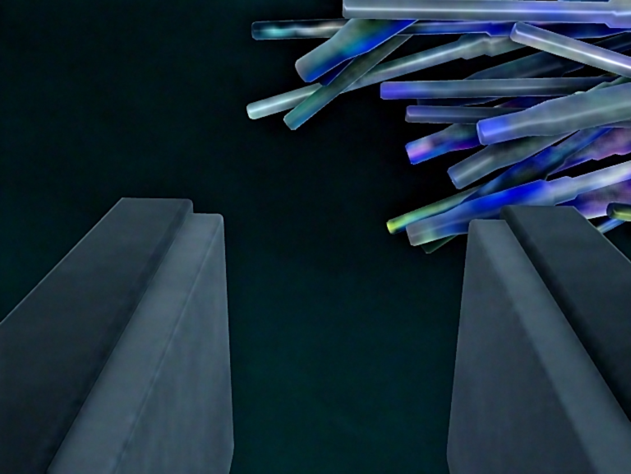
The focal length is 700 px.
How far back from the lens is the thin rod at pixel column 461, row 219 in mm? Tell me briefly.
I'd say 90 mm.
Estimate how far the thin rod at pixel column 461, row 219 lies from the spot at pixel column 179, row 160 in the physical scene. (Unit: mm) Tell me briefly.
About 41 mm.
Report the depth value at the spot at pixel column 139, row 241. (Unit: mm) Tell me briefly.
That's 54 mm.
Depth ordering question: the spot at pixel column 261, row 440 in front of the spot at pixel column 52, row 441 relative to the camera?
nope
Camera distance of the spot at pixel column 179, row 160 in mm? Tell me briefly.
Looks like 100 mm.
